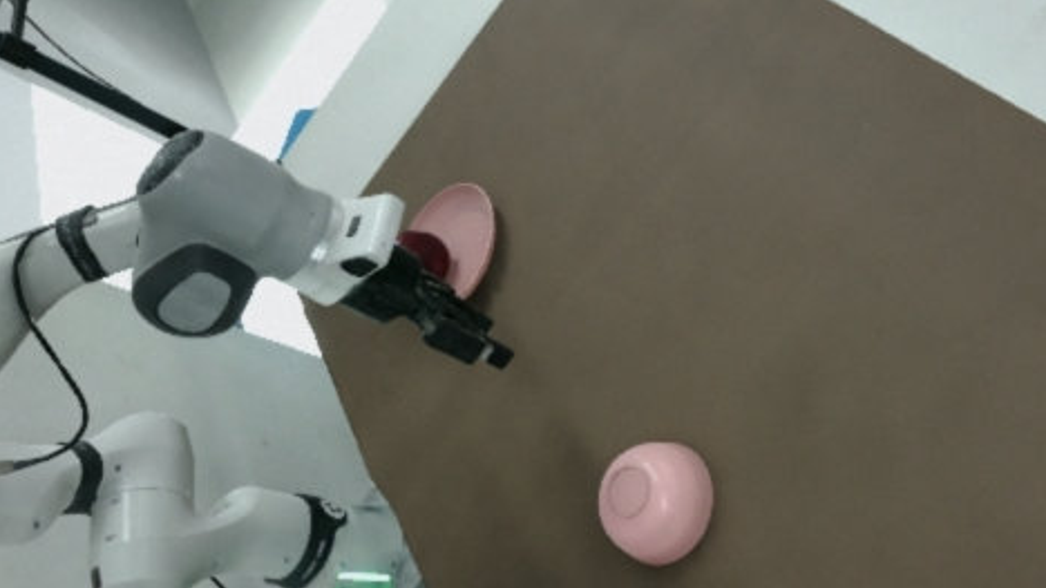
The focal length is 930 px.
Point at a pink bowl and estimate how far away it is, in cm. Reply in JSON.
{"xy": [662, 504], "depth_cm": 85.3}
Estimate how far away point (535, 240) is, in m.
1.175
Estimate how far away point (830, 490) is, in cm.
80.5
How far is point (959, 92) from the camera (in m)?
0.850
